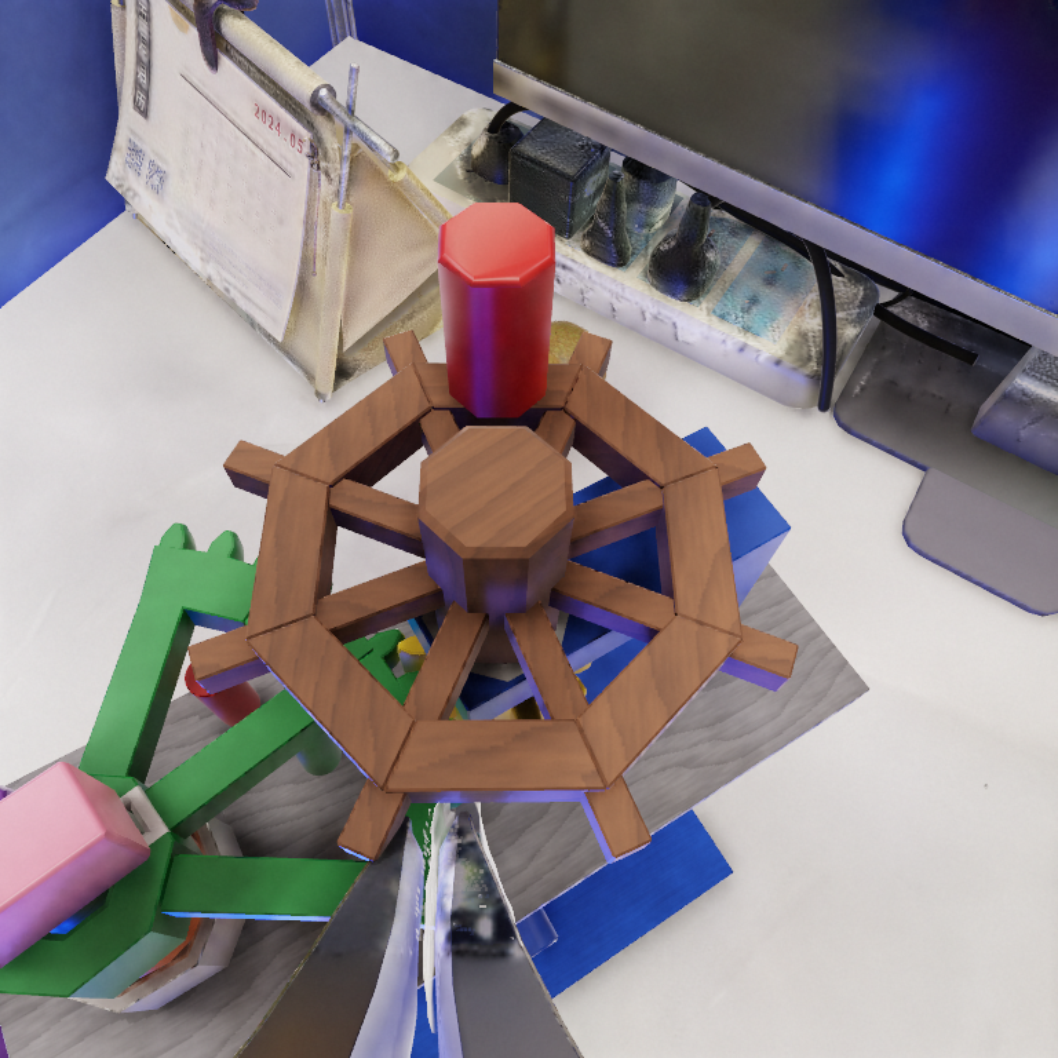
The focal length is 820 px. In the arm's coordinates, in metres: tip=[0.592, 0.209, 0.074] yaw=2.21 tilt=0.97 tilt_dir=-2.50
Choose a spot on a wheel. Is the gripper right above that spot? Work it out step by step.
Wheel: pixel (485, 492)
Where the gripper would land: (440, 867)
Error right in the picture ~ 0.007 m
Error up in the picture ~ 0.035 m
Picture right, in the arm's axes = (cos(yaw), sin(yaw)) = (cos(2.21), sin(2.21)) = (-0.597, 0.803)
Picture up, in the arm's axes = (-sin(yaw), cos(yaw)) = (-0.803, -0.597)
Move = error right * picture right + error up * picture up = 0.007 * (-0.597, 0.803) + 0.035 * (-0.803, -0.597) = (-0.032, -0.015) m
Goal = tip + move = (0.592, 0.209) + (-0.032, -0.015) = (0.560, 0.194) m
Distance to move = sqrt((-0.032)**2 + (-0.015)**2) = 0.035 m
Lined up (within 0.02 m)? 0.035 >= 0.02, so no
